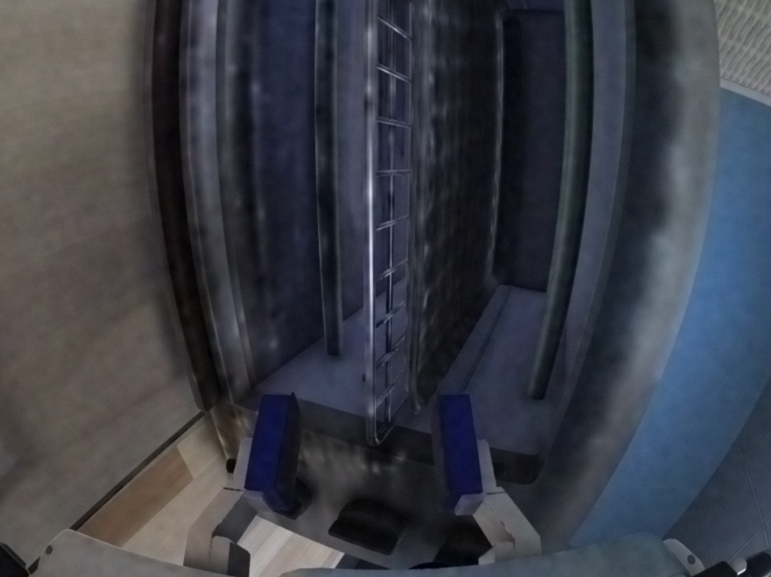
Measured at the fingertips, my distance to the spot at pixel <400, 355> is 0.111 meters.
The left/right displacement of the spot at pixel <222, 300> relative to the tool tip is 0.070 meters to the left.
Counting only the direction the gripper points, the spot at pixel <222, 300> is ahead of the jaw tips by 0.054 meters.
